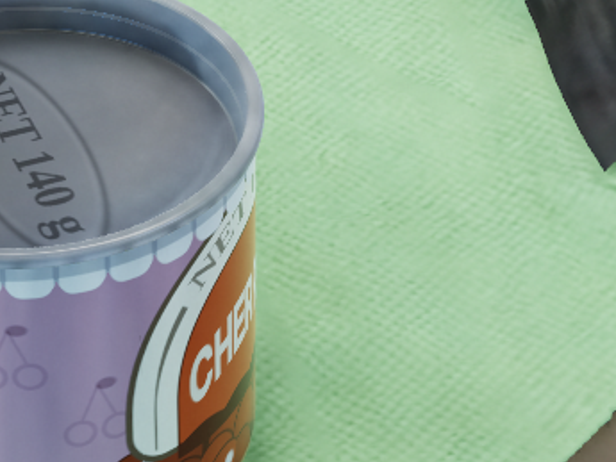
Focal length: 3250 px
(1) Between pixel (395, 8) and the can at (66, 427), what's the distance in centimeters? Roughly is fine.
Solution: Looks like 15cm.
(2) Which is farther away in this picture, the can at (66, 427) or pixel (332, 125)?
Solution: I'd go with pixel (332, 125).
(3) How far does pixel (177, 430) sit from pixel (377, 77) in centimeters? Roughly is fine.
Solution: About 12cm.
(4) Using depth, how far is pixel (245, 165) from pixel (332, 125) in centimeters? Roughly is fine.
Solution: That's roughly 10cm.
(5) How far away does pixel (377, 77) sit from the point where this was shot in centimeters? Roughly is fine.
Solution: It's roughly 54cm from the lens.
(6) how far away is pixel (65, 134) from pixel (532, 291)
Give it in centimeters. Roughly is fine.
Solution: Straight line: 9cm.
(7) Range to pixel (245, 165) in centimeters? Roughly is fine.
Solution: Approximately 43cm.
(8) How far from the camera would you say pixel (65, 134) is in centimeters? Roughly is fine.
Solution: About 45cm.
